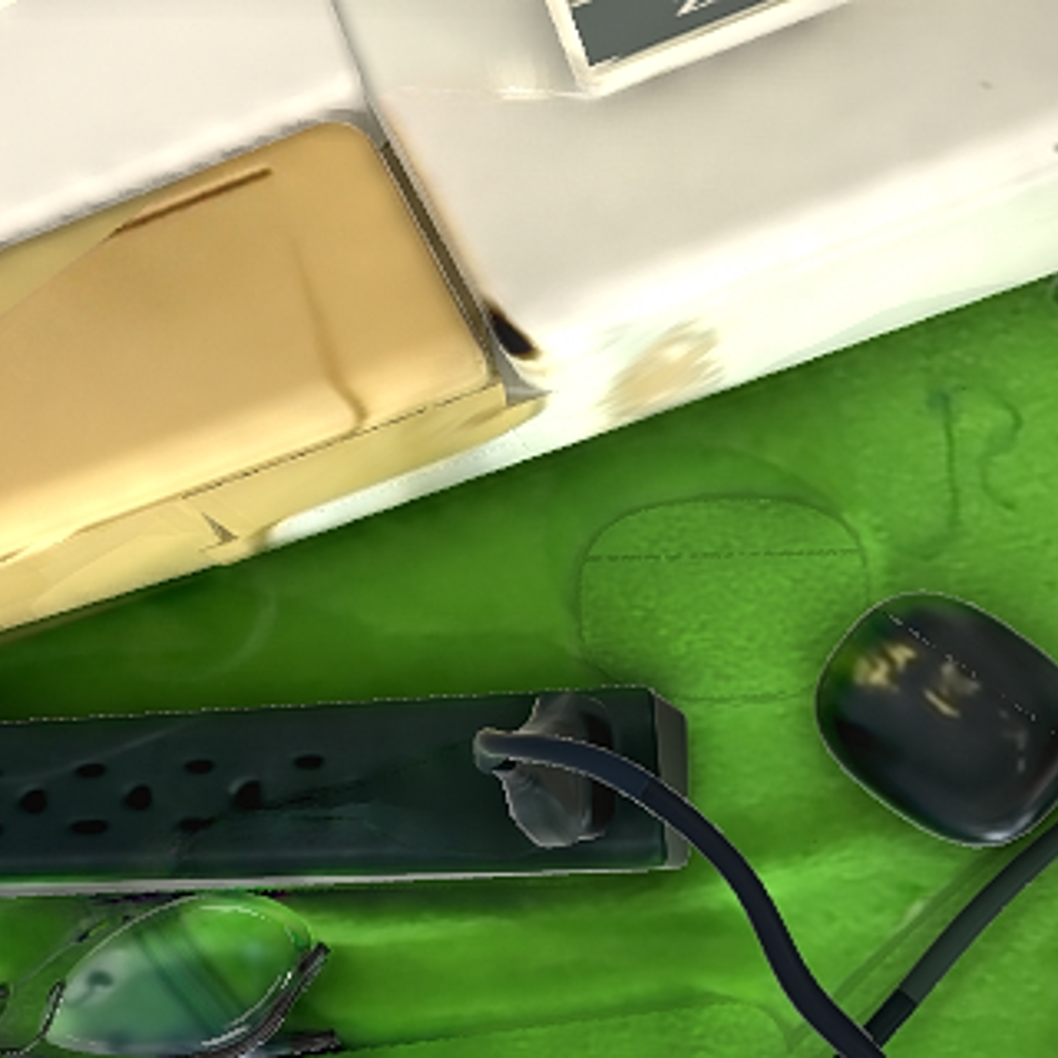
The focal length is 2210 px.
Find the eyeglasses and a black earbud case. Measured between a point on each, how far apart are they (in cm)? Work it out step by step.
Eyeglasses: at (180, 960), depth ≈ 52.1 cm
Black earbud case: at (986, 709), depth ≈ 47.3 cm
Gap in the image plane ≈ 18.6 cm
Depth gap = 52.1 − 47.3 = 4.8 cm
Distance = √(gap in the image plane² + depth gap²) = √(18.6² + 4.8²) = 19.2 cm
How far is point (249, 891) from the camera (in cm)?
53.3
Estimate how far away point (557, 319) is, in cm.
45.3
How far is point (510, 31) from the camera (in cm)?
46.8
